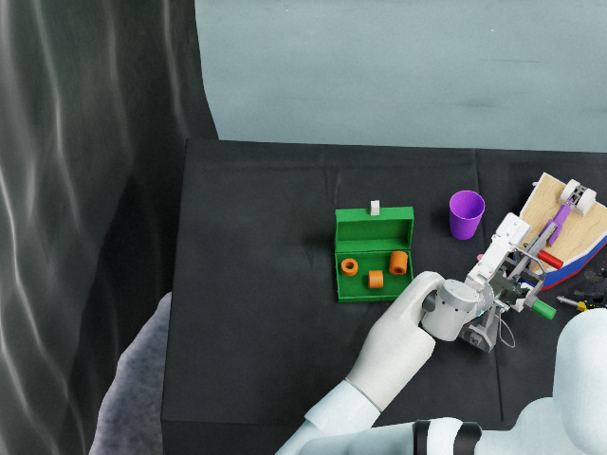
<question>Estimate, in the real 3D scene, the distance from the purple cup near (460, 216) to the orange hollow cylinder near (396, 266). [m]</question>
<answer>0.17</answer>
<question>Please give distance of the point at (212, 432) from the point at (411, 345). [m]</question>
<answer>0.48</answer>
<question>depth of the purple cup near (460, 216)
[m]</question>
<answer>2.67</answer>
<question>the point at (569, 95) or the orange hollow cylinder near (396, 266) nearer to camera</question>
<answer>orange hollow cylinder near (396, 266)</answer>
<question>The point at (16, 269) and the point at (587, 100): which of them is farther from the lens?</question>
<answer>point at (587, 100)</answer>
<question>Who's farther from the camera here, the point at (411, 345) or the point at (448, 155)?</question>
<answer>point at (448, 155)</answer>
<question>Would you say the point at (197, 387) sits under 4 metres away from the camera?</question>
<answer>yes</answer>
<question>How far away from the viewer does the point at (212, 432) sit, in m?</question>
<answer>2.47</answer>
